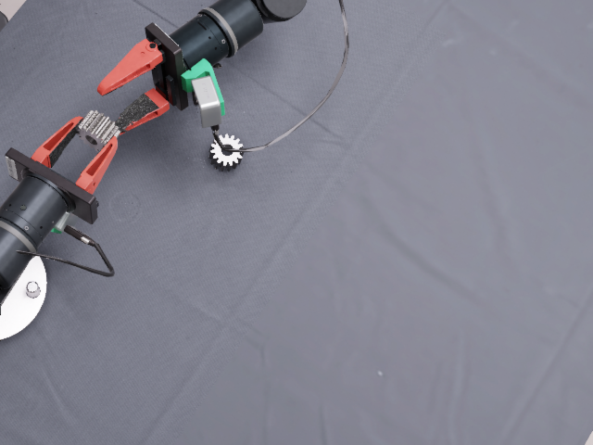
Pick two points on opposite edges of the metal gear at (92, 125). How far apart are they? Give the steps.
Real size: about 3.8 cm
Edges: (84, 117), (108, 141)
Size in pixels = sqrt((108 - 84)^2 + (141 - 117)^2) = 34 px
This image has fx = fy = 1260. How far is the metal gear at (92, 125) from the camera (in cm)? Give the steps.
Depth = focal length * real size / size in pixels = 1260 * 3.8 / 34 = 140.8 cm
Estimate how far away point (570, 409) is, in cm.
157.6
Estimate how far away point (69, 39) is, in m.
1.593
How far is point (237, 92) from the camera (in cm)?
161.1
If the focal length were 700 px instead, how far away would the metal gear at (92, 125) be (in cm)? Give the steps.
Depth = focal length * real size / size in pixels = 700 * 3.8 / 34 = 78.2 cm
